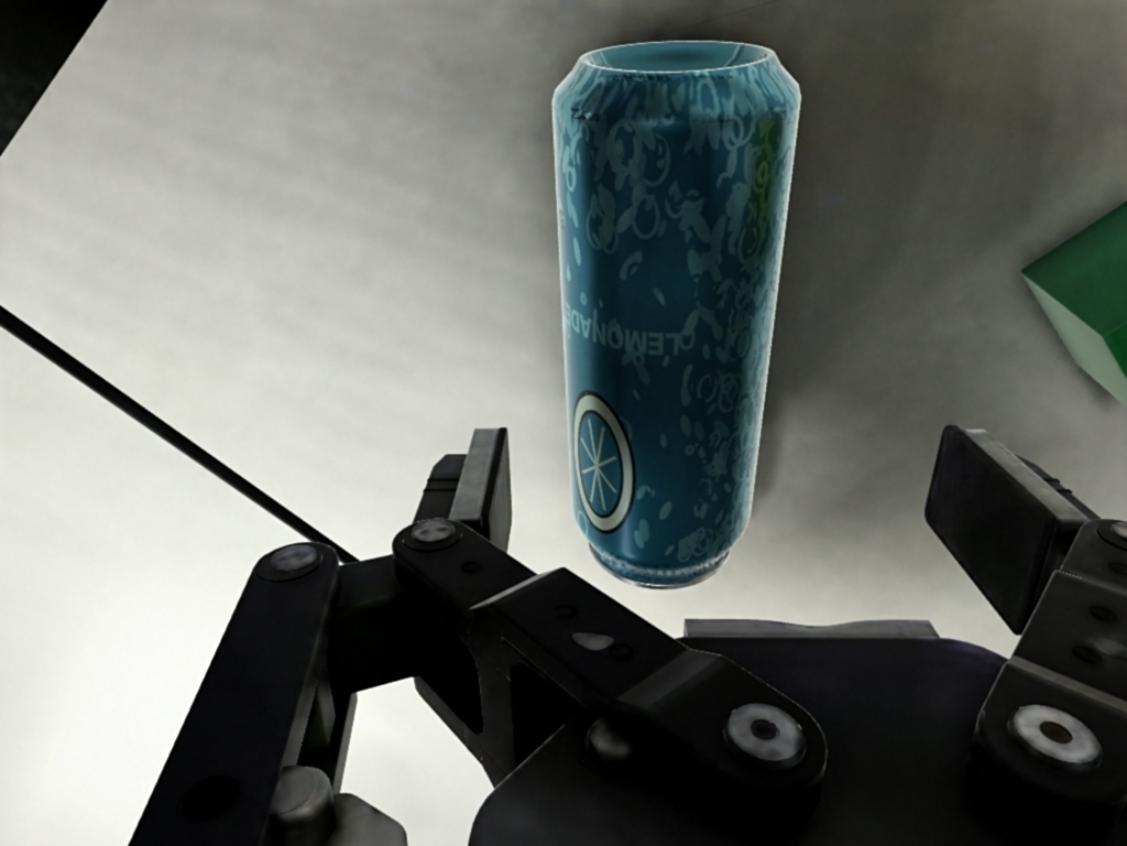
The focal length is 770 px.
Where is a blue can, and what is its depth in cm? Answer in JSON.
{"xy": [691, 259], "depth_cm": 19.5}
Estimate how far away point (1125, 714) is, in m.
0.070
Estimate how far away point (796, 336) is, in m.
0.279
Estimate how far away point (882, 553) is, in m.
0.337
